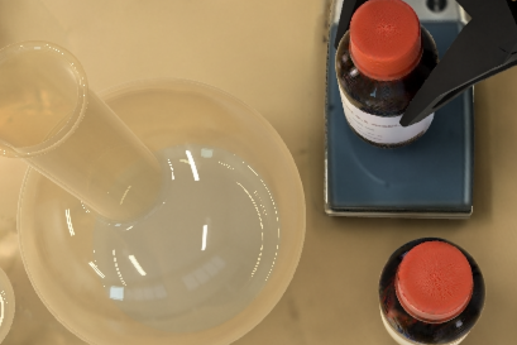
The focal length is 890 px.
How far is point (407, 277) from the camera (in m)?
0.350
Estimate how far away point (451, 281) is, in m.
0.348
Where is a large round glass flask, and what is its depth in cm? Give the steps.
Location: (211, 235)
Opposite edges: (89, 343), (159, 77)
Size in pixels = sqrt((159 - 89)**2 + (343 - 77)**2) = 275 px
True size ~ 11.6 cm
Distance from the camera = focal length * true size / size in pixels = 890 * 11.6 / 275 = 37.5 cm
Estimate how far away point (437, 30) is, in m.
0.469
